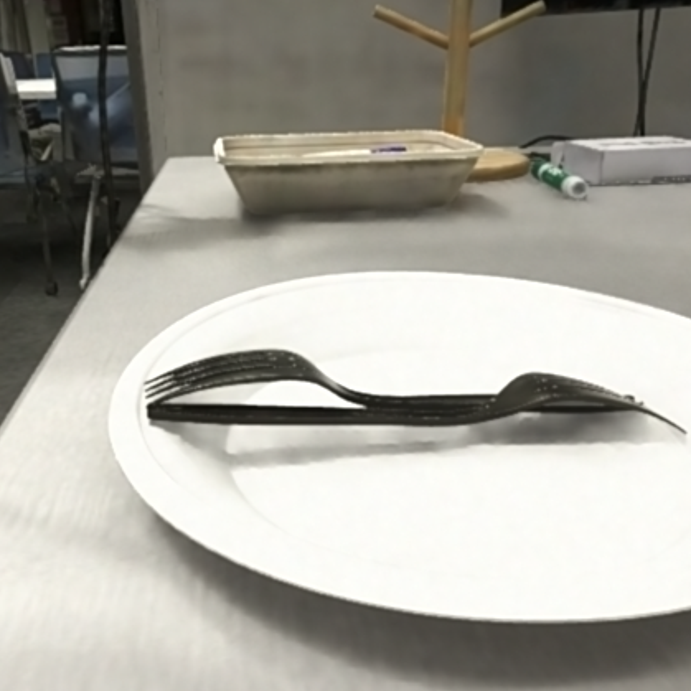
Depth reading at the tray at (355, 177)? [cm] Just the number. 59.1
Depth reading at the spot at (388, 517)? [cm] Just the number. 21.4
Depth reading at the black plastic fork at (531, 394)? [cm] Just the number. 24.7
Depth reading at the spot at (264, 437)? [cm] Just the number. 25.5
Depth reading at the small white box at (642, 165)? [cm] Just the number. 73.6
